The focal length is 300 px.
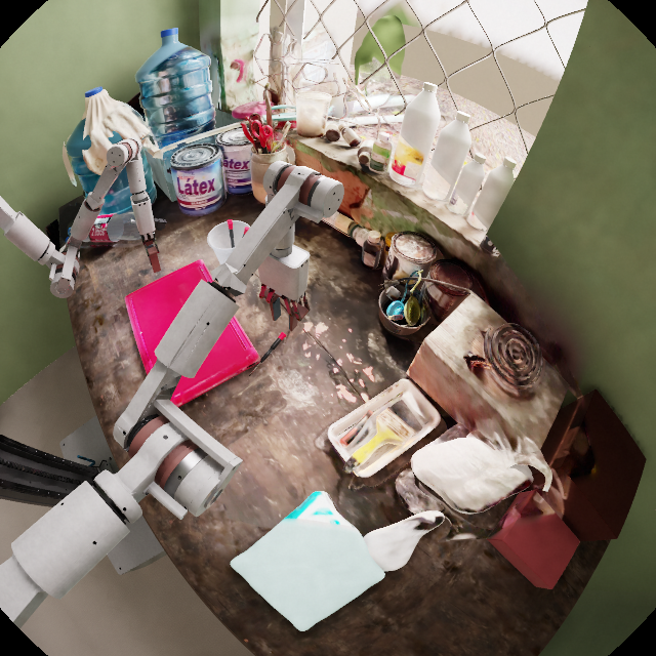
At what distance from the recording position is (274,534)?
40.8 cm

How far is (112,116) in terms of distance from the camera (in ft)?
1.74

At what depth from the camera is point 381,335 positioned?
0.69 metres

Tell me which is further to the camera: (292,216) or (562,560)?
(562,560)

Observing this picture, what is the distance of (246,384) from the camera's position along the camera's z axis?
0.60m

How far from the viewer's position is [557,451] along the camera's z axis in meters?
0.45

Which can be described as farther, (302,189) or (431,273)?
(431,273)

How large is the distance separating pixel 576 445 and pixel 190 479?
655 millimetres

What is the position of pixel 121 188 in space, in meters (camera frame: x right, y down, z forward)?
(-0.656, -0.444, 0.711)

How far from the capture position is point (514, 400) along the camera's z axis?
0.46m

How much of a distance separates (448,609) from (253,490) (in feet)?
1.54

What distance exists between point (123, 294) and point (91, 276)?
17.2 cm

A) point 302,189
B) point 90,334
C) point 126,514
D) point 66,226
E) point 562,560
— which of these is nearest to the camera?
point 126,514

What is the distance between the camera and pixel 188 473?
24.4 cm

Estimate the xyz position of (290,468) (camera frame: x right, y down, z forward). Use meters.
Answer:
(-0.070, 0.265, 0.514)

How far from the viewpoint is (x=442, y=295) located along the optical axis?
617mm

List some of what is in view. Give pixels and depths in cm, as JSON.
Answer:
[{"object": "white plastic bag", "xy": [472, 478], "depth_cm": 46.0}, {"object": "rectangular block", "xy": [444, 371], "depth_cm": 52.7}, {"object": "blue water jug", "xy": [177, 85], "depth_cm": 61.9}, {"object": "red box", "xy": [533, 551], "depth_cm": 37.5}, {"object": "white bottle", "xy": [419, 145], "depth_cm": 59.1}]

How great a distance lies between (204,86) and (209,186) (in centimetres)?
36.7
